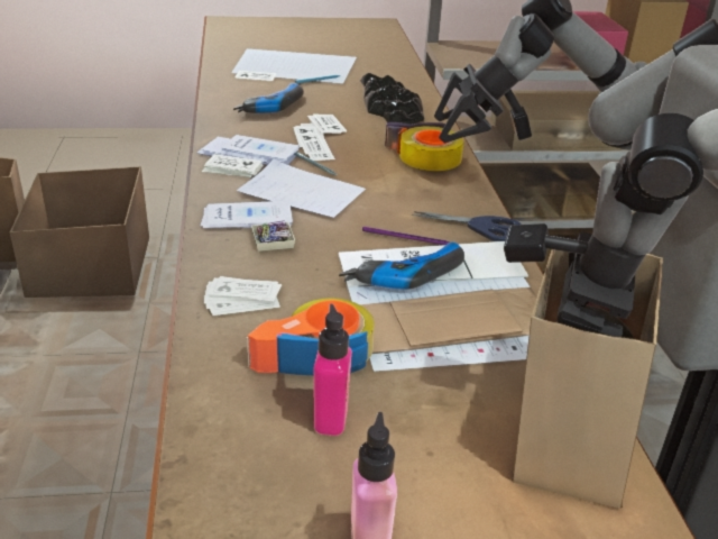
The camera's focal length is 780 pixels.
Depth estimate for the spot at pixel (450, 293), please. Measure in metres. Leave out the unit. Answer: 1.22
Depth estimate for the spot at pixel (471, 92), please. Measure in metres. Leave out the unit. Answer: 1.19
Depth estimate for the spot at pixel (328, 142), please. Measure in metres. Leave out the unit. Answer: 1.70
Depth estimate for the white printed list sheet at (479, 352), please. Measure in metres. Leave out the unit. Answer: 1.10
